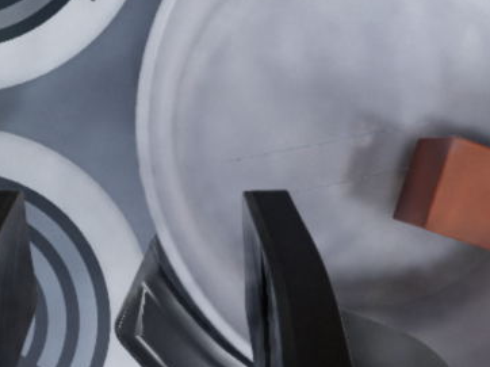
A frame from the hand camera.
Q: wrist camera: gripper needs up or down to point at the spot at (356, 301)?
A: down
Q: How far to the side of the end effector does the reddish-brown block located at (460, 201) lie?
A: right by 3.0 in
Q: side-to-side offset of the spot at (356, 301) from fingertips
A: right by 2.3 in
Q: Tell me the distance from the viewpoint to the reddish-brown block located at (460, 201).
A: around 6.1 in
Q: Where does the spot at (475, 240) sit laterally compared with the fingertips?
A: right by 3.2 in
